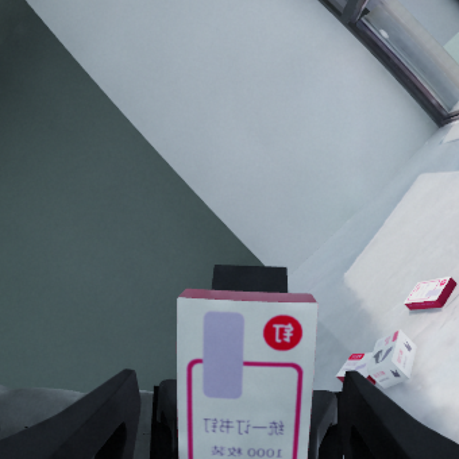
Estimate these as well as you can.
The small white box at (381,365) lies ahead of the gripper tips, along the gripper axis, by 0.249 m.
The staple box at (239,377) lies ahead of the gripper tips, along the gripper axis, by 0.006 m.
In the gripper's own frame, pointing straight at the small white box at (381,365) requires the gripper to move down.
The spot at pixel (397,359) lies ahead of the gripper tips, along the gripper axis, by 0.249 m.
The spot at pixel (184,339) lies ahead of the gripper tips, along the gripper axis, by 0.010 m.
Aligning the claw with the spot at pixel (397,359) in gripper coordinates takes 0.145 m to the right and 0.208 m down.
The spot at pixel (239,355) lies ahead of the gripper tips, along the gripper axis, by 0.008 m.
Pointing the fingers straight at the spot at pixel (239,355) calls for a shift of 0.000 m to the right and 0.006 m up.
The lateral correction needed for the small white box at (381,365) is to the right.
